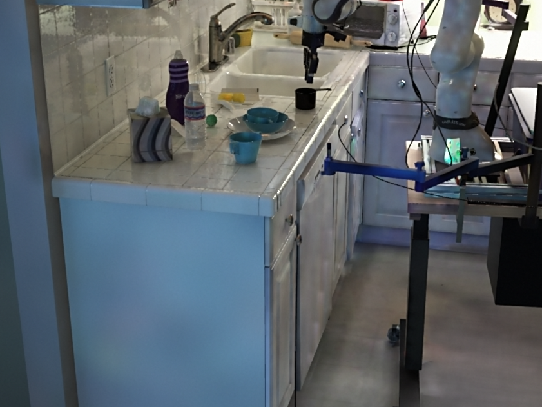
In this picture, how far from the camera is the cabinet door near (285, 340)? A rough figure will do. Spell it out. Answer: two hundred seventy-eight centimetres
In this picture, how far from the camera is the black measuring cup near (301, 97)? A rough figure will do. Spell it out. Answer: three hundred fourteen centimetres
In this picture, how far from the camera is the striped tissue box near (150, 120)? A rough figure will do. Spell it out. Answer: two hundred sixty-three centimetres
